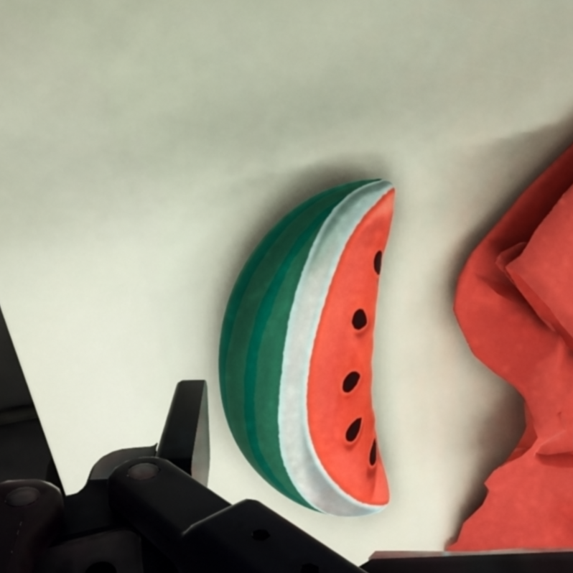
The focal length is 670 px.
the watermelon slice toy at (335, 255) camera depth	22 centimeters
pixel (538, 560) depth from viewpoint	9 centimeters
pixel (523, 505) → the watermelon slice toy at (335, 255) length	14 centimeters
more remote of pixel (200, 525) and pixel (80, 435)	Pixel (80, 435)
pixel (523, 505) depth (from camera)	27 centimeters
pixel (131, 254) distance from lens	25 centimeters
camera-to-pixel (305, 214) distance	23 centimeters
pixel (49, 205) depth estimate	25 centimeters
